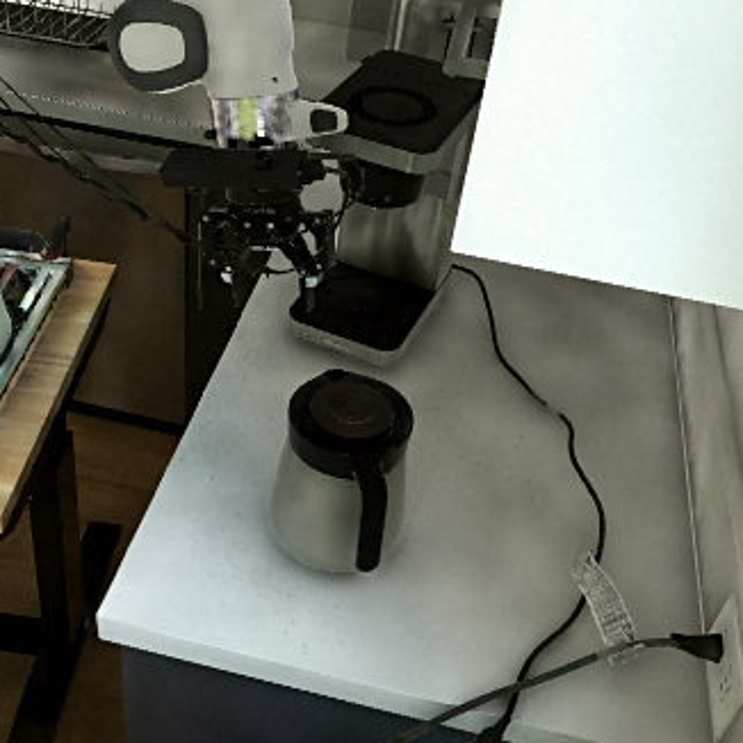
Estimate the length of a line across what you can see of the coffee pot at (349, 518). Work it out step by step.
True span ≈ 21.5 cm
Edge pixels: (323, 569), (365, 376)
Span in pixels = √((365 − 323)² + (569 − 376)²) = 198 px
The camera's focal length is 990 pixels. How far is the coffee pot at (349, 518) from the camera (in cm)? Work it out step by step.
Distance from the camera = focal length × true span / span in pixels = 990 × 21.5 / 198 = 107.5 cm
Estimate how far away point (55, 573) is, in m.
1.728
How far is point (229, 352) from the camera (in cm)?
137.8
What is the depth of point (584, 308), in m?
1.539
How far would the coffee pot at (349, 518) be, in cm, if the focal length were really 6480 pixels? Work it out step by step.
Distance from the camera = focal length × true span / span in pixels = 6480 × 21.5 / 198 = 703.6 cm
